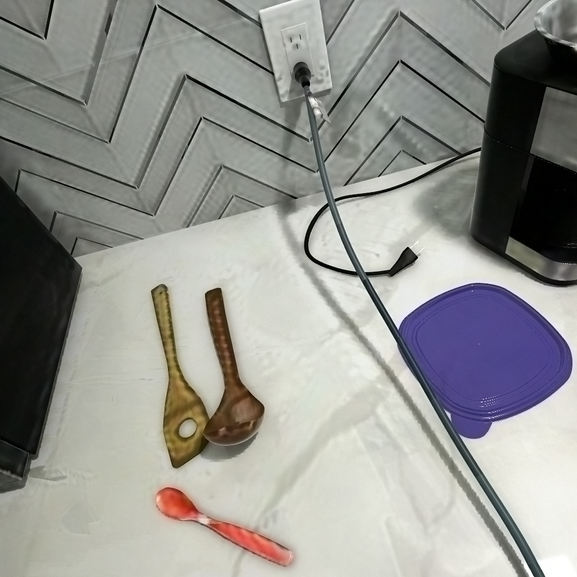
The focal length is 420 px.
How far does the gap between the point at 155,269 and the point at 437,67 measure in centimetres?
54.5

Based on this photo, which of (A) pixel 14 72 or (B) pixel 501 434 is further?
(A) pixel 14 72

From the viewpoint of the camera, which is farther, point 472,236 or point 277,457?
point 472,236

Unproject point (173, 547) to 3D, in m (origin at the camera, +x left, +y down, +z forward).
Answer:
(0.121, 0.273, 0.440)

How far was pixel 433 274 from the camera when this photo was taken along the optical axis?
0.586 m

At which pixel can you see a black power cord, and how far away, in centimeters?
(388, 190), 71.1 centimeters

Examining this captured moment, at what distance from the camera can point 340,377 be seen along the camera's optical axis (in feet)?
1.704

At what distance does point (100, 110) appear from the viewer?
0.598 metres

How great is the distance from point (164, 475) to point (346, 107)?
1.867 feet

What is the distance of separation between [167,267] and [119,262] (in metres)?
0.105

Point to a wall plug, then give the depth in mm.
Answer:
(301, 75), 556 mm

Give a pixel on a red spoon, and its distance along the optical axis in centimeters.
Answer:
(167, 503), 46.7 centimeters

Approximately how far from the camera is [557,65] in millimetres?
395

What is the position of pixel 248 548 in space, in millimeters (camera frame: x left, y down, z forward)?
(40, 259, 417)

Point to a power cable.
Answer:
(533, 566)

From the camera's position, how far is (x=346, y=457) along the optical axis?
0.458 metres

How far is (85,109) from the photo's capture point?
59.5cm

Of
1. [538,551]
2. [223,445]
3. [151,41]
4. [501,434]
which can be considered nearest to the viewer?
[538,551]

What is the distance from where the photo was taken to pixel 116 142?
0.637m

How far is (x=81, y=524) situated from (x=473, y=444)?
443 millimetres

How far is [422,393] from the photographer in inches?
19.06

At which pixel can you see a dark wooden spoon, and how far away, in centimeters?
(228,419), 50.8 centimeters

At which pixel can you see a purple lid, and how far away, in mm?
(522, 345), 488 mm
